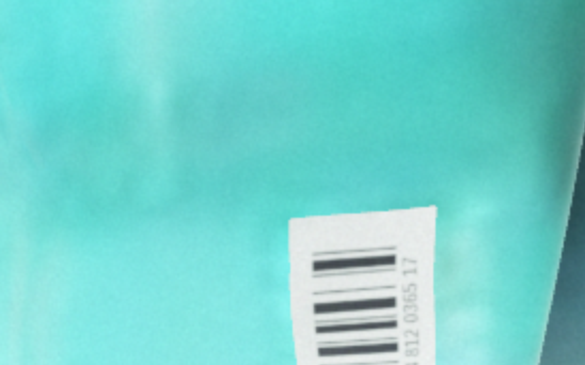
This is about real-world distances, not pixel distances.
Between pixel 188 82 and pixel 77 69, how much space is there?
1.4 cm

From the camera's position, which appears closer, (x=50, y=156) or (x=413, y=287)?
(x=50, y=156)

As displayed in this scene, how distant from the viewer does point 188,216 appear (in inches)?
6.74

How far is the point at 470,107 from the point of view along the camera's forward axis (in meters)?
0.16

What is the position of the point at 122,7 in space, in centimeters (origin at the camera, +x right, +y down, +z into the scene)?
(-2.0, -2.1, 14.9)

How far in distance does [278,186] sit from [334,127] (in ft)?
0.04

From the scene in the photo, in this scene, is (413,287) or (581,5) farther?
(413,287)

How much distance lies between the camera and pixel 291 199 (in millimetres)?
170

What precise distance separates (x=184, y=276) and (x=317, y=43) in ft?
0.14

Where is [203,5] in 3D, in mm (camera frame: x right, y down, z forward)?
(-11, -21, 150)

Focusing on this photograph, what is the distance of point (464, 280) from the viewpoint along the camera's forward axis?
7.20 inches

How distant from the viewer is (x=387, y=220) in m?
0.17

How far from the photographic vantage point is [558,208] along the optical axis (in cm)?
18.1

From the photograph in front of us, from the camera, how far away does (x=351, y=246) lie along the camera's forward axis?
0.577 feet

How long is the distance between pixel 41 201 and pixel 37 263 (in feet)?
0.05

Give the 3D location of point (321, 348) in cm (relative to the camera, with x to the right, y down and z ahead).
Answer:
(0.4, 2.5, 19.0)

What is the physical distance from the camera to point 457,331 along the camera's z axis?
0.19 metres

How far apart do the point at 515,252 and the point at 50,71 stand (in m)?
0.07

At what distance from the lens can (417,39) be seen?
0.512 feet
